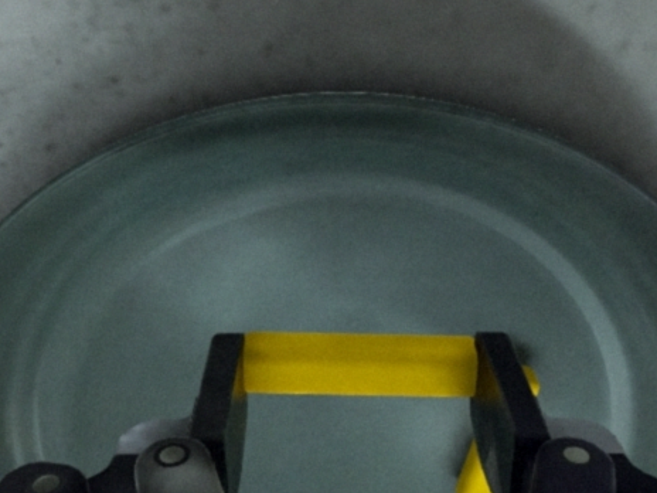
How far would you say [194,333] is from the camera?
234mm

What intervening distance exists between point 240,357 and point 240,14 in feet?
0.314

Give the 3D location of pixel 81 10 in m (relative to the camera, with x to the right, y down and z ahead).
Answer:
(-0.065, -0.062, 0.199)

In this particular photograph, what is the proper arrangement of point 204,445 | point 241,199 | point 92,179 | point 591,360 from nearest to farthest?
point 204,445
point 92,179
point 241,199
point 591,360

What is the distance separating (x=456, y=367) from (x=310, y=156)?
0.076m

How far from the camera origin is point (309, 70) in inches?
8.09

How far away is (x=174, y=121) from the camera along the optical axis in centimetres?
17.3

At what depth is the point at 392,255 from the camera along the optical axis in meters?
0.223

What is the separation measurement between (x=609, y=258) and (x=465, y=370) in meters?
0.081

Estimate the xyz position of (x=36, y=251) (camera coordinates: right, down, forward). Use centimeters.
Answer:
(-8.0, 0.1, 20.8)

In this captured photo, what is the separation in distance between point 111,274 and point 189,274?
0.023 meters

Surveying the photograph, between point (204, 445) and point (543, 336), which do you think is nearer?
point (204, 445)

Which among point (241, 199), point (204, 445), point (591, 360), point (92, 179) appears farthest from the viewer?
point (591, 360)

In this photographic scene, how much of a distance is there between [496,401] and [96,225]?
12.4 centimetres

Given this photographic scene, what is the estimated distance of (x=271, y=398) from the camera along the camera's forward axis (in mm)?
243

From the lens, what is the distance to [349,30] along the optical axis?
0.201 metres

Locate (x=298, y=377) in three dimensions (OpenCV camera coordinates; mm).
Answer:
(-6, 28, 160)

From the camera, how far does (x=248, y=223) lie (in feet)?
0.719

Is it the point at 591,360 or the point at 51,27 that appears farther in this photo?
the point at 591,360

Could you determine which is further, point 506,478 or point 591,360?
point 591,360

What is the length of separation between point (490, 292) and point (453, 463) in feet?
0.211

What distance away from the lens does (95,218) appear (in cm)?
21.0

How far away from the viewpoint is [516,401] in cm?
13.7
